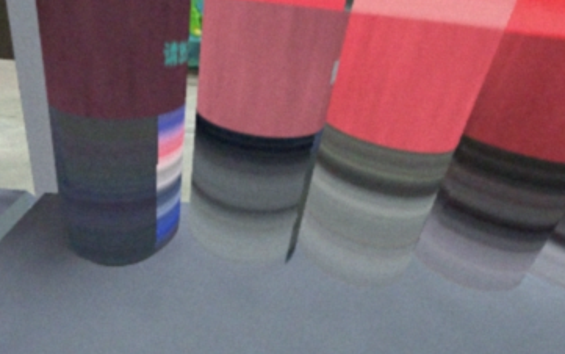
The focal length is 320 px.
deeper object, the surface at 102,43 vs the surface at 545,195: The surface at 545,195.
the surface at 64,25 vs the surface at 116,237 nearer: The surface at 64,25.
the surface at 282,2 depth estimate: 155mm.
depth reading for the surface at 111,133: 177mm.
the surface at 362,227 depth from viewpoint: 242mm.
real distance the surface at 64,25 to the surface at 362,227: 226mm.
